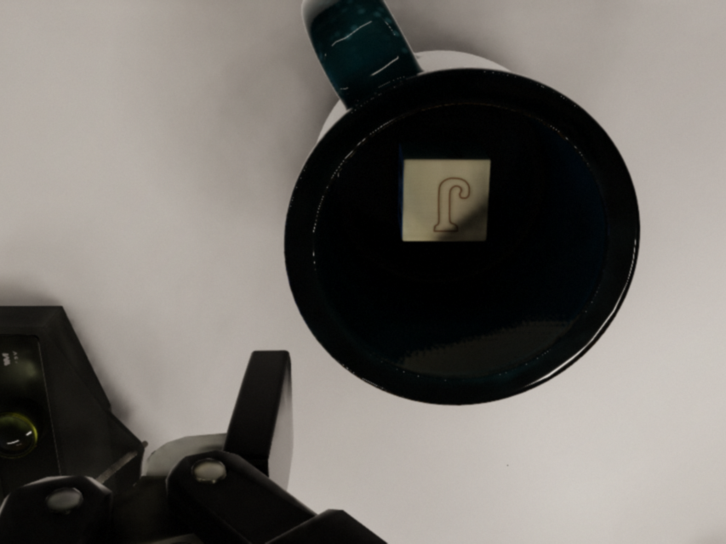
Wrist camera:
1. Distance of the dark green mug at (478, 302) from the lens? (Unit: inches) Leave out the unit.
12.2
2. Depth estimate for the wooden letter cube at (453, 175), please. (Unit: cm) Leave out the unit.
28.6
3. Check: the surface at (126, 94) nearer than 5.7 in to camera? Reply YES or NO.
NO.
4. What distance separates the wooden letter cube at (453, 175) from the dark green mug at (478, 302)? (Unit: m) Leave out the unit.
0.051
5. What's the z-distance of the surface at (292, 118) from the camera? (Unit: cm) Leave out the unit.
32.4
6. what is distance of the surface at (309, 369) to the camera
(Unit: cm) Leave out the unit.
36.2
